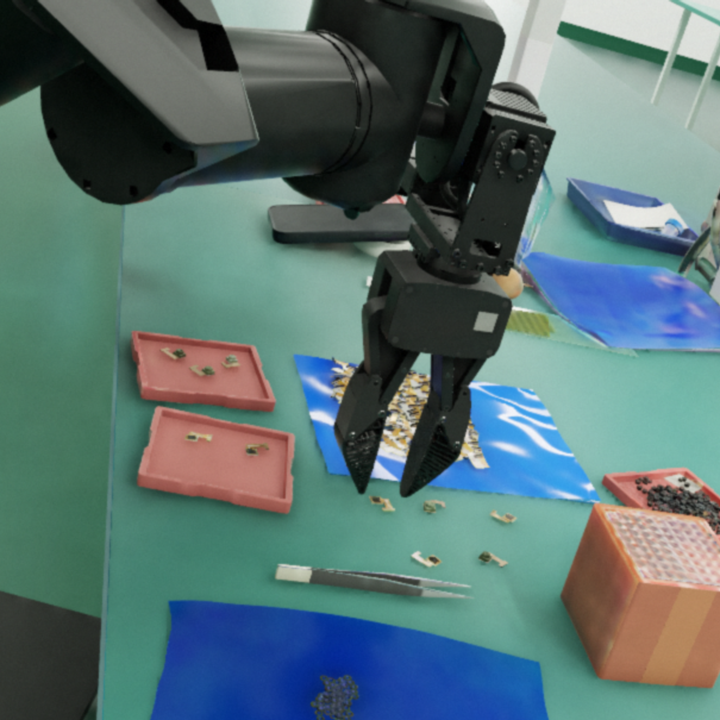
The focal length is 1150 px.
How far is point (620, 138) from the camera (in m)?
2.301
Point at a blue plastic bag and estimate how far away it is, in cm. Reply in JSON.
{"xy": [626, 315], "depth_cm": 133.9}
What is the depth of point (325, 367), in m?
0.997
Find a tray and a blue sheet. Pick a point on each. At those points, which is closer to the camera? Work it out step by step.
Tray: pixel (179, 383), depth ≈ 88.6 cm
Blue sheet: pixel (232, 683), depth ≈ 61.5 cm
Depths: 61.5 < 88.6
Closer to the camera: blue sheet
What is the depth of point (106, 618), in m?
0.639
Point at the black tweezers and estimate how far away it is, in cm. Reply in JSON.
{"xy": [333, 576], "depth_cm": 72.0}
